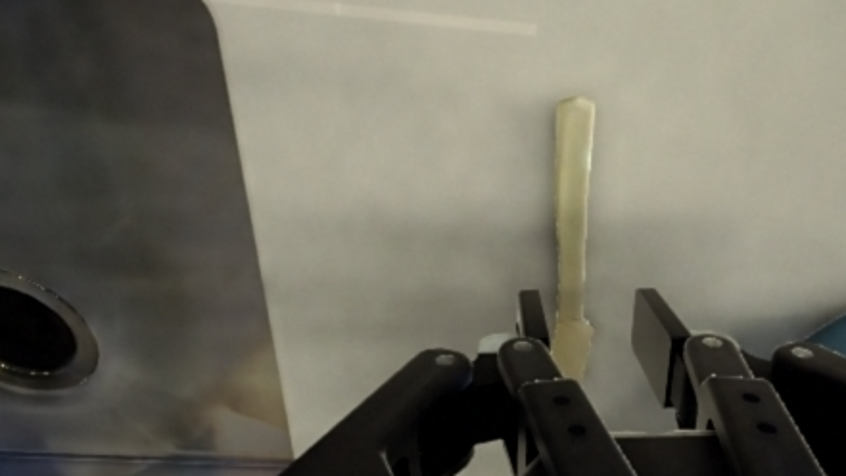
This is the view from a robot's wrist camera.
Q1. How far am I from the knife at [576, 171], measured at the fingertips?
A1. 4.7 cm

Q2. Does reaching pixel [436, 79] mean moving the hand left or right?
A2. left

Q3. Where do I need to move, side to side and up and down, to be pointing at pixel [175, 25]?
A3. left by 20.1 cm / up by 10.1 cm

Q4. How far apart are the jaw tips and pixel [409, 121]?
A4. 8.3 cm

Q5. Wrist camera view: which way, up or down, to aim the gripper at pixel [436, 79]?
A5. up

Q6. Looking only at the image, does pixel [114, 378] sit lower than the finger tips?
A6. yes

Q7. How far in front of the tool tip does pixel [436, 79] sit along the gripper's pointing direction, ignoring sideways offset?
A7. 1.1 cm

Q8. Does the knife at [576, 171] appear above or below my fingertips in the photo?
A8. above

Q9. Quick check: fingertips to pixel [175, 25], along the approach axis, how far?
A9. 16.5 cm

